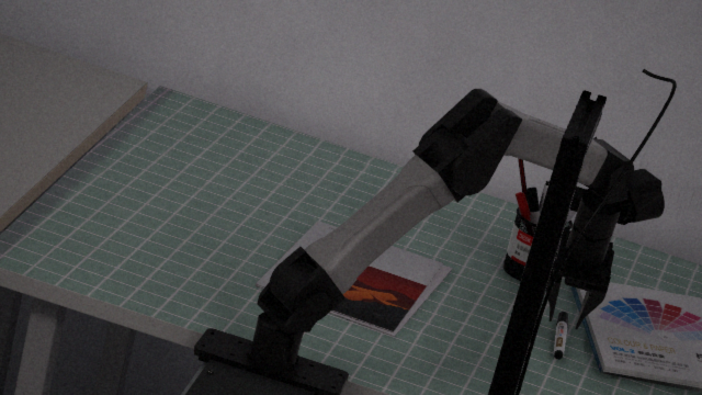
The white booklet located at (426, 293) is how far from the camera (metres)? 3.23
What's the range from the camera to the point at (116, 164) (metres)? 3.40
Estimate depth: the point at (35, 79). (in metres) 3.64
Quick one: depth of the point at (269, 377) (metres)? 2.86
